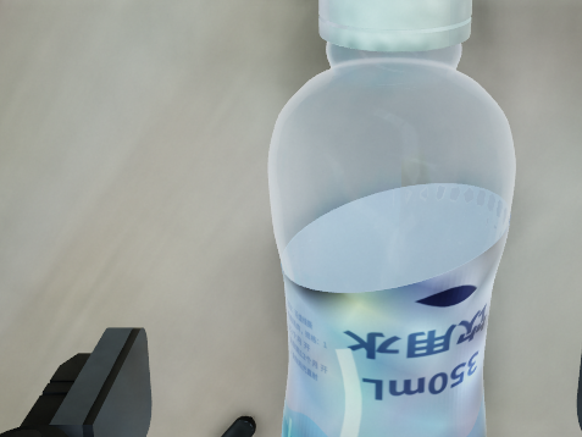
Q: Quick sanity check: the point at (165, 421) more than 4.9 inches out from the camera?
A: Yes
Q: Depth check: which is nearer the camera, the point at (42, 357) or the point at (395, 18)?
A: The point at (395, 18)
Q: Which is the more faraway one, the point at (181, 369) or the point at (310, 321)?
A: The point at (181, 369)
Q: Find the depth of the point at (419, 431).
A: 7.4 inches
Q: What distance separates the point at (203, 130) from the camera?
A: 8.8 inches
